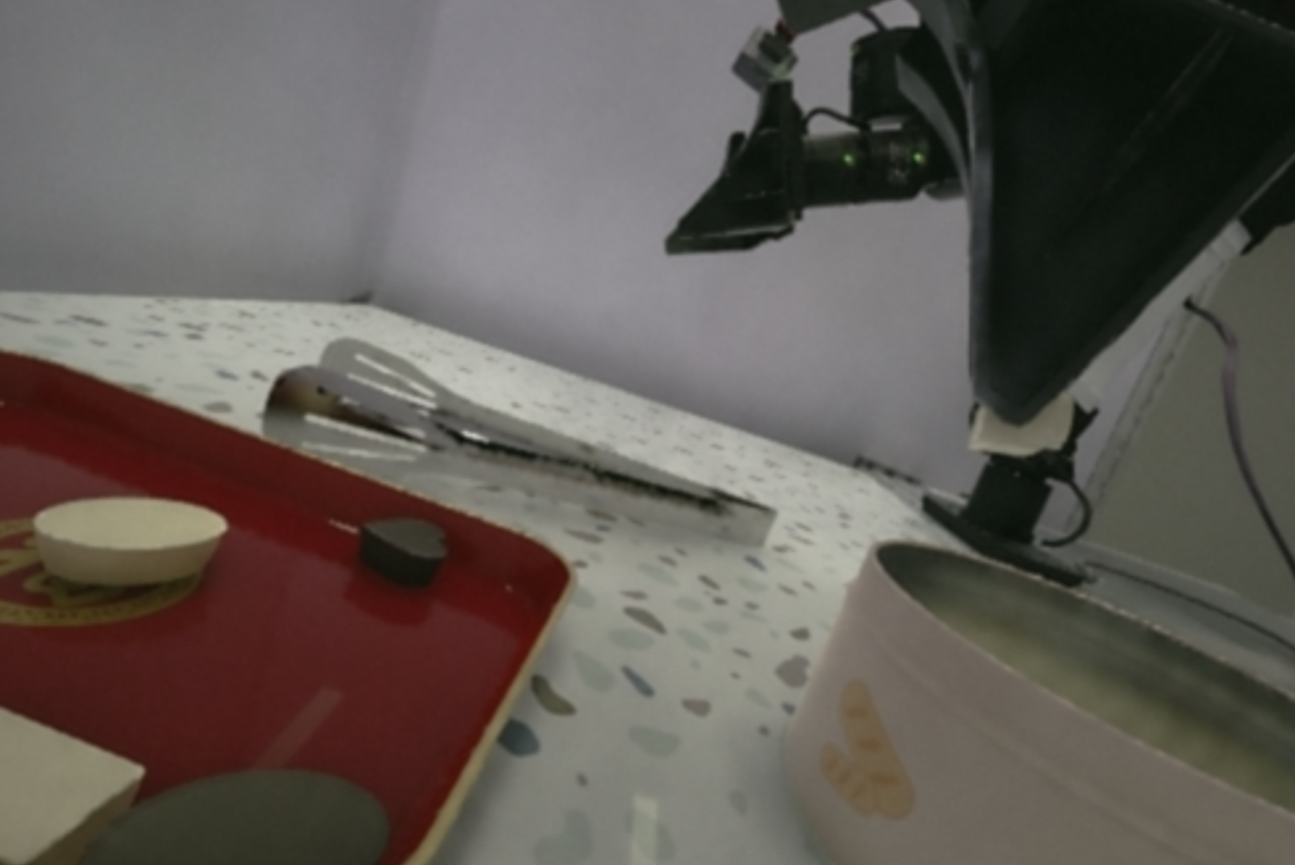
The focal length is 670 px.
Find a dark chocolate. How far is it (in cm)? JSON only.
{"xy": [382, 553], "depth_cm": 21.1}
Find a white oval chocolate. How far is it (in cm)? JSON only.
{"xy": [187, 540], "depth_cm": 17.3}
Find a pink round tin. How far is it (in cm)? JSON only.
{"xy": [1107, 826], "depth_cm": 11.9}
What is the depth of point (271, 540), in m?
0.214
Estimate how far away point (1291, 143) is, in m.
0.120
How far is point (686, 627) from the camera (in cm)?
26.2
